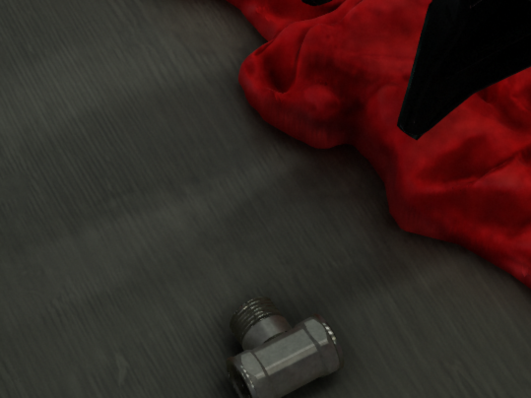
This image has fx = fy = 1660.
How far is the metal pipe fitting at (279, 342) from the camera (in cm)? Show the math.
Actual size: about 4.5 cm
Opposite edges: (227, 371), (324, 319)
Size in the image = sqrt((324 - 227)^2 + (371 - 319)^2) = 110 px
Distance = focal length * actual size / size in the image = 1660 * 4.5 / 110 = 67.9 cm
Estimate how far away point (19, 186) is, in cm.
73.7
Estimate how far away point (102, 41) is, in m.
0.79
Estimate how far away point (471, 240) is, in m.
0.72
